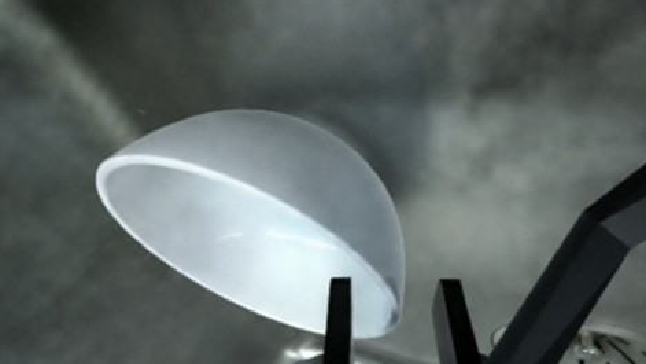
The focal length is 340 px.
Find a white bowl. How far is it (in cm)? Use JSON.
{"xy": [317, 214], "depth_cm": 8.4}
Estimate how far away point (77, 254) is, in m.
0.178
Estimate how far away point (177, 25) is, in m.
0.118
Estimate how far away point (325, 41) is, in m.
0.103
